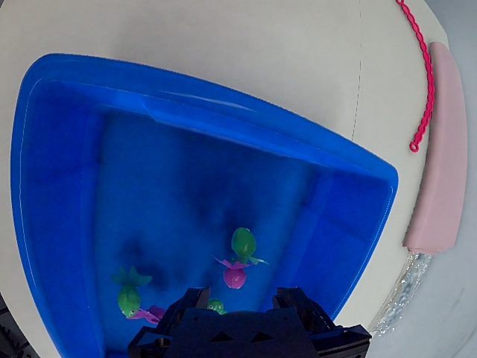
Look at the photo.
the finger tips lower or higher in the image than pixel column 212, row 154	Lower.
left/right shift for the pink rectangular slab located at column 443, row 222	392 mm right.
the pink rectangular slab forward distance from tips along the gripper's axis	119 mm.
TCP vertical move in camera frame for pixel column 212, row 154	Up.
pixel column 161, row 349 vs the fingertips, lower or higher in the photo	Lower.
